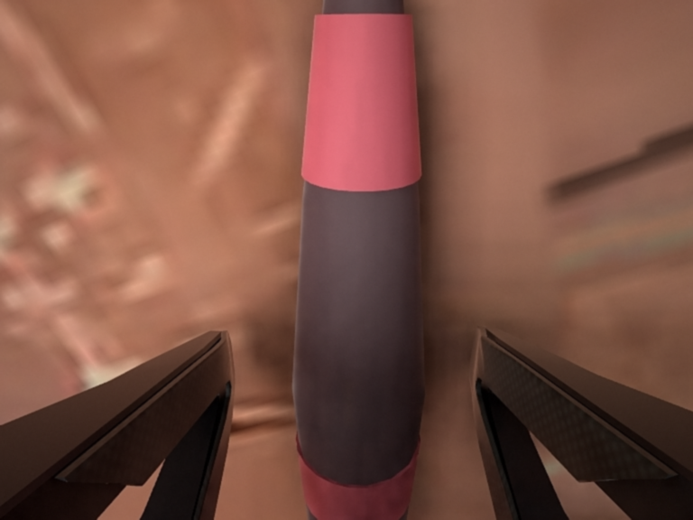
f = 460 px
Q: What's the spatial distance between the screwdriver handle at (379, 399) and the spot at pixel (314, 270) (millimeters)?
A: 27mm.
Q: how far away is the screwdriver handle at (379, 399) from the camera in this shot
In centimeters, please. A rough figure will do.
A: 8cm.
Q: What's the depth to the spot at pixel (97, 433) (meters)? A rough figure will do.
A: 0.05m.
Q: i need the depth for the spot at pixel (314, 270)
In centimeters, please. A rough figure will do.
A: 8cm.
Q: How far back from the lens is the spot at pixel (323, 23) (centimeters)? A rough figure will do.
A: 6cm.
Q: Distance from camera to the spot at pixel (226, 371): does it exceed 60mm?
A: Yep.
